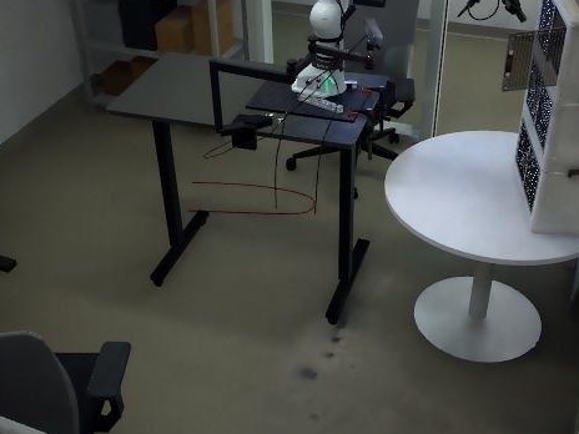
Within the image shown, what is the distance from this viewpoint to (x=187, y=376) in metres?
3.342

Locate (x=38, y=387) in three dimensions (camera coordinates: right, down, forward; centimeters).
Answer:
(-70.1, 47.5, 214.6)

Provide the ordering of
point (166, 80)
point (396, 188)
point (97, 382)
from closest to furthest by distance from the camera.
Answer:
point (97, 382) < point (396, 188) < point (166, 80)

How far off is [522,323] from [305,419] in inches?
43.54

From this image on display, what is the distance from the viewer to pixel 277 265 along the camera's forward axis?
3.928 m

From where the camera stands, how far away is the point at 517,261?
2799mm

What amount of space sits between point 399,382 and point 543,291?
922mm

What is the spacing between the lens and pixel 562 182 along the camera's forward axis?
9.100 ft

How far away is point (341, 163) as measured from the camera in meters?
3.330

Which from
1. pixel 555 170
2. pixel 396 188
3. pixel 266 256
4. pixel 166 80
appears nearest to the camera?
pixel 555 170

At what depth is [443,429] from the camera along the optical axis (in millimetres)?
3096

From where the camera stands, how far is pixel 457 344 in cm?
343.7

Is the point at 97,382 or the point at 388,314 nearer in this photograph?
the point at 97,382

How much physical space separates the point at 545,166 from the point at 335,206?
1.705m

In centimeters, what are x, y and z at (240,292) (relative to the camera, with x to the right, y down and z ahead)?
(-23.9, 36.6, 376.8)

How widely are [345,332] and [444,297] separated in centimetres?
51.8

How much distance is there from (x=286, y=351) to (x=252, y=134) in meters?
1.018

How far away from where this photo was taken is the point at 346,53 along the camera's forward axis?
105.79 inches

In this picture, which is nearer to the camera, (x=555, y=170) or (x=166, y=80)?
(x=555, y=170)

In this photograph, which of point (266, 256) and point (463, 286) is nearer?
point (463, 286)

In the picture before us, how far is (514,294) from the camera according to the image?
369.4cm

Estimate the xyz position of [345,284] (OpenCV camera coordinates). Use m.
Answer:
(0.260, 0.320, 3.678)

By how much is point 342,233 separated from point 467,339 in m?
0.717
